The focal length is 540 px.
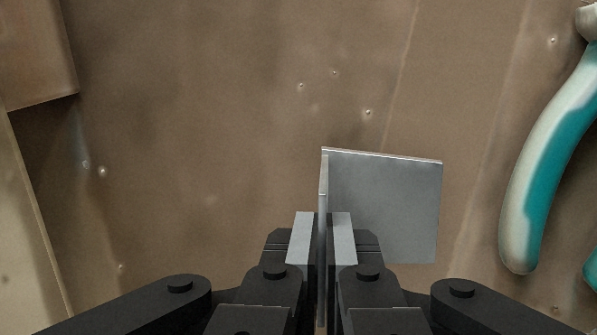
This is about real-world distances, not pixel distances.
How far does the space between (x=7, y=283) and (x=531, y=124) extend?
19.9cm

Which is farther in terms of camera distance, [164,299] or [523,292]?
[523,292]

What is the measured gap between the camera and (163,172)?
22.7 centimetres

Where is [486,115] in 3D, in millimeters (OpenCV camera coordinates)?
(76, -21, 213)

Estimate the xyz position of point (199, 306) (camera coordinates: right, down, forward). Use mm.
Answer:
(-19, 26, 104)

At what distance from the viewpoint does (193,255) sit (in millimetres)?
236

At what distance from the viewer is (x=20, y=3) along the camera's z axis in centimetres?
18.6

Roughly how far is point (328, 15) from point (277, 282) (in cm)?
12.8

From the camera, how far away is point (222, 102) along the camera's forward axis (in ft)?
0.714

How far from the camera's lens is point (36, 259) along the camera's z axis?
177 mm

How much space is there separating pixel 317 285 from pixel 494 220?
0.111m

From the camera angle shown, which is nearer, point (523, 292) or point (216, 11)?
point (216, 11)

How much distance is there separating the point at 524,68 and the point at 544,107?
0.018 meters

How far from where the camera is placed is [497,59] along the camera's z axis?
0.678 feet

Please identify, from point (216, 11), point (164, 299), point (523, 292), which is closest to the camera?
point (164, 299)

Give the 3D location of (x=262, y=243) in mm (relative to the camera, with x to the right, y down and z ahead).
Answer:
(-15, 32, 233)

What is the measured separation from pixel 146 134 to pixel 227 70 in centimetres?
4.3

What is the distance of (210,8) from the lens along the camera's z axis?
20.8 centimetres

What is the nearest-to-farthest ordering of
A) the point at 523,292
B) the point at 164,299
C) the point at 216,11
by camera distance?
the point at 164,299 < the point at 216,11 < the point at 523,292

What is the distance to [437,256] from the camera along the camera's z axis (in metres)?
0.230

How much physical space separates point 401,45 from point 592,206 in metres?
0.105

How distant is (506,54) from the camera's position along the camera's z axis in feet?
0.676
